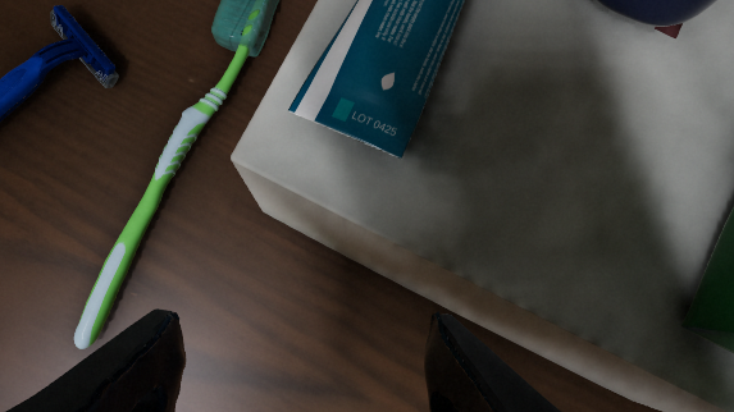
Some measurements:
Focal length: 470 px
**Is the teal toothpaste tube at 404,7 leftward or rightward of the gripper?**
right

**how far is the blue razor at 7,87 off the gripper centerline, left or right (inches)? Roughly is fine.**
left: 5 inches

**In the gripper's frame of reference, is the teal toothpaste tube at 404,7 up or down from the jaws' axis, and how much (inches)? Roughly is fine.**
up: 2 inches

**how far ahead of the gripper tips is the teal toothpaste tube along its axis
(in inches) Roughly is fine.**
2 inches

